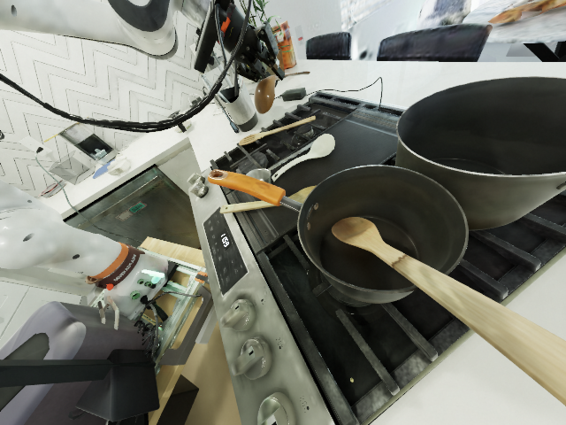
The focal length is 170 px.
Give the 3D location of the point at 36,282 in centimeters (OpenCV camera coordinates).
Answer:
(-161.3, 46.0, 112.9)

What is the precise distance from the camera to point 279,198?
24.7 cm

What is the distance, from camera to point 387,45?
2.820 feet

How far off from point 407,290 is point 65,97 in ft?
6.55

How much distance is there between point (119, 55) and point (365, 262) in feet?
6.06

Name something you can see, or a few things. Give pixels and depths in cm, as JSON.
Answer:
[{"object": "utensil storage bucket", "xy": [241, 114], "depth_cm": 72.0}, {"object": "wooden spoon", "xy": [536, 345], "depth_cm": 8.2}, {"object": "black stovetop grate", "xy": [342, 106], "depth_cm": 58.5}, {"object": "brown wooden ladle", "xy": [265, 87], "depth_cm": 41.7}, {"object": "range knob", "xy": [237, 312], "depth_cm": 28.8}]

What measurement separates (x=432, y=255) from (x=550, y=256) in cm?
16.0

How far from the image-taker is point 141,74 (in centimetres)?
122.3

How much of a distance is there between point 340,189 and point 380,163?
186mm

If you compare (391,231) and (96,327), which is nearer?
(391,231)

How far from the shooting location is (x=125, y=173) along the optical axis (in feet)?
3.30

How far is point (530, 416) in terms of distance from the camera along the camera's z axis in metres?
0.17

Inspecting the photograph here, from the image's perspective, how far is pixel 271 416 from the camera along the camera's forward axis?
20.3 cm

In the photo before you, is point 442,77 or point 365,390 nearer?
point 365,390

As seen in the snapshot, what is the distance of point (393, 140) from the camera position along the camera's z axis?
41.9 cm

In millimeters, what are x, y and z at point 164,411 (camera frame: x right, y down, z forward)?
(-370, 618, 536)

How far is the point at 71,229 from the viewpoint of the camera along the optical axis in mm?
427

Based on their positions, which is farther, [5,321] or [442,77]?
[5,321]
